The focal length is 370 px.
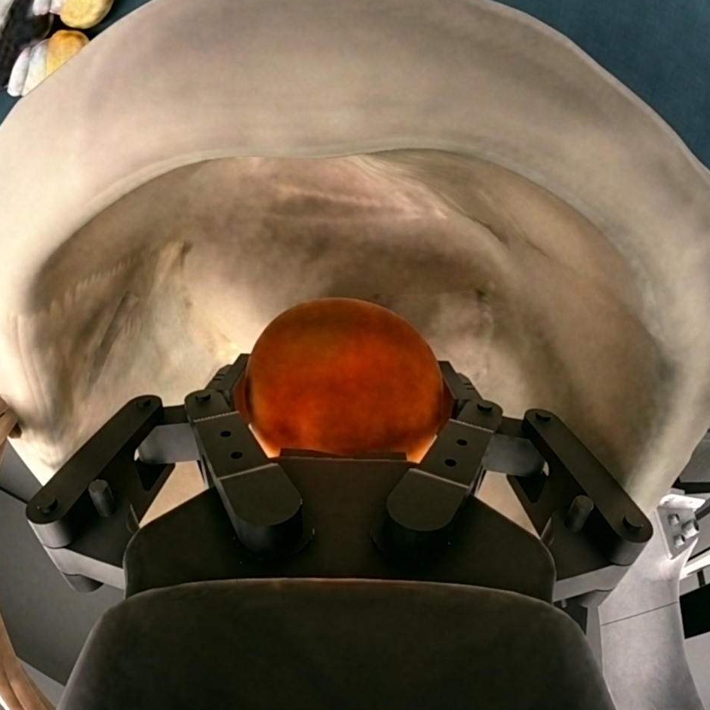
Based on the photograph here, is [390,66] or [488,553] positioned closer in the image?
[390,66]

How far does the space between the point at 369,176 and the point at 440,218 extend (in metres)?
0.031

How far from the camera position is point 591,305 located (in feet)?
0.217

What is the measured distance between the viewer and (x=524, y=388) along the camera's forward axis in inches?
5.73

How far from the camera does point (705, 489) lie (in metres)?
0.337

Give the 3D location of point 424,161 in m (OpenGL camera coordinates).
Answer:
(0.014, 0.037, -0.064)

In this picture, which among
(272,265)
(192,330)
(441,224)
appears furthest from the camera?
(192,330)

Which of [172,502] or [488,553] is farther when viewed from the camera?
[172,502]

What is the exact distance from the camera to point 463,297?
0.520 feet

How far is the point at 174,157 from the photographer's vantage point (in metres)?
0.028

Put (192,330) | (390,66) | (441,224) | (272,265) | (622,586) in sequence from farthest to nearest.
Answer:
(622,586)
(192,330)
(272,265)
(441,224)
(390,66)

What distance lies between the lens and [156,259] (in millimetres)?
128

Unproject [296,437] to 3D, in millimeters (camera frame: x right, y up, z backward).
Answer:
(-17, -24, -107)

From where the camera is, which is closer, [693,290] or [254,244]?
[693,290]

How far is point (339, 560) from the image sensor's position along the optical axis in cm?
5.7

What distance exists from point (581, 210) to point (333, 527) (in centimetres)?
6.3

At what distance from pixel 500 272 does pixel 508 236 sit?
0.034 metres

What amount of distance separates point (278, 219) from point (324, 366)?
2.74 inches

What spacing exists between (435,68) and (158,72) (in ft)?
0.073

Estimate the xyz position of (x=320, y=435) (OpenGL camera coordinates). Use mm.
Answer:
(-10, -23, -105)

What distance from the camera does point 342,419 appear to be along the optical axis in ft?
0.340

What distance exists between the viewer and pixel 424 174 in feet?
0.269

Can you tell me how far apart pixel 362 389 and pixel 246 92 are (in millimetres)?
88
